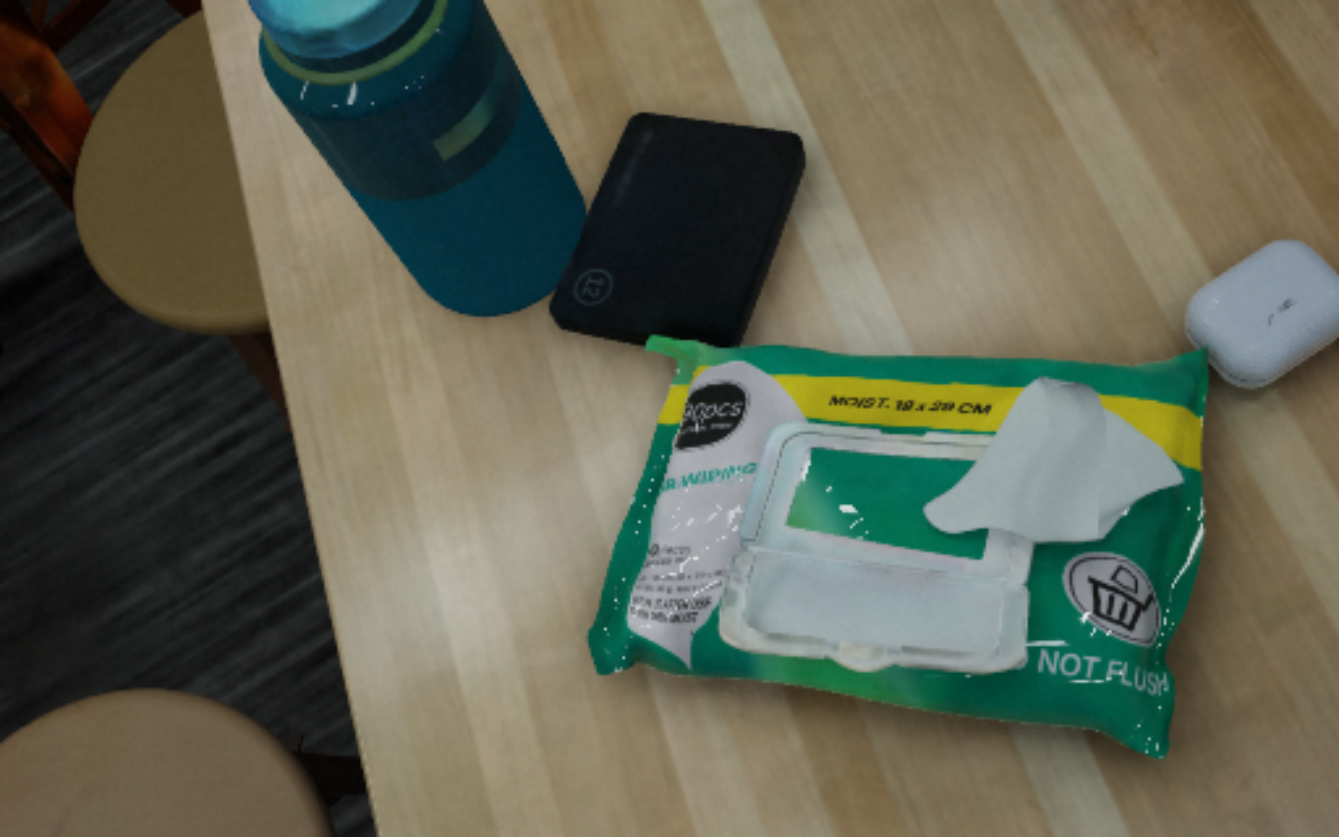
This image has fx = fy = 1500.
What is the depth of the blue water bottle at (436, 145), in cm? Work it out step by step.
Physical size ~ 8.9 cm
Edges: (348, 191), (533, 95)
Apparent size = sqrt((533 - 348)**2 + (191 - 95)**2) = 208 px
Depth = focal length * physical size / apparent size = 1500 * 8.9 / 208 = 64.2 cm
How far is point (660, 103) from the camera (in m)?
0.759
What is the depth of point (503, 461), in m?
0.695
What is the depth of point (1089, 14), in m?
0.727
